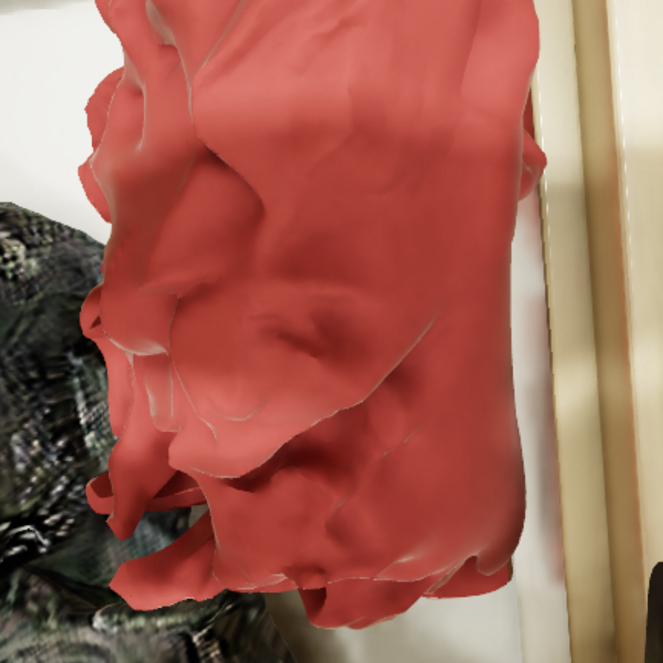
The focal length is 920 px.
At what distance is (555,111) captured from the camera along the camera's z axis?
251 mm

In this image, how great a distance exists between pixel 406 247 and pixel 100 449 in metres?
0.22

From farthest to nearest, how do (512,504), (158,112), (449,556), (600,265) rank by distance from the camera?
(512,504), (449,556), (600,265), (158,112)

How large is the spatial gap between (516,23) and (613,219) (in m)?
0.05

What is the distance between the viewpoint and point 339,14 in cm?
17.2

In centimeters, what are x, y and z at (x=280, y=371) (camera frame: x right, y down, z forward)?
(-1.1, 0.9, 19.9)

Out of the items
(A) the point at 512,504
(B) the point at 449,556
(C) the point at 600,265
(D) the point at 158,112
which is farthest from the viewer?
(A) the point at 512,504

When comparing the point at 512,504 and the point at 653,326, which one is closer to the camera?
the point at 653,326

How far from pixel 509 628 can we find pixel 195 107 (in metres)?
0.29

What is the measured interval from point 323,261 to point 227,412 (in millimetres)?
41

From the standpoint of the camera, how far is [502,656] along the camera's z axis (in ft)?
1.31

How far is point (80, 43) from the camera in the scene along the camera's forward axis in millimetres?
396

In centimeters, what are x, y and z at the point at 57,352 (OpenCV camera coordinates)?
(-11.3, 0.9, 37.0)

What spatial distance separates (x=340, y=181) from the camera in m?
0.19

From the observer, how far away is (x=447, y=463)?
0.797 feet

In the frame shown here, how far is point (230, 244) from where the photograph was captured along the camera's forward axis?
0.646 ft

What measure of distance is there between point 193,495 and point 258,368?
11.3 centimetres

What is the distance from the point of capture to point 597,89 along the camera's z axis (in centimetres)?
22.7

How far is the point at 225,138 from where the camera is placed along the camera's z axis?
7.33 inches

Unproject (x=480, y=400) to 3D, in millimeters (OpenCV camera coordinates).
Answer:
(38, 18, 243)

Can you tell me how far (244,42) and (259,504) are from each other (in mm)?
115

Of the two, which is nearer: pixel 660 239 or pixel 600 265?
pixel 660 239

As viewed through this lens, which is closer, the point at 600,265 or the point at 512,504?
the point at 600,265
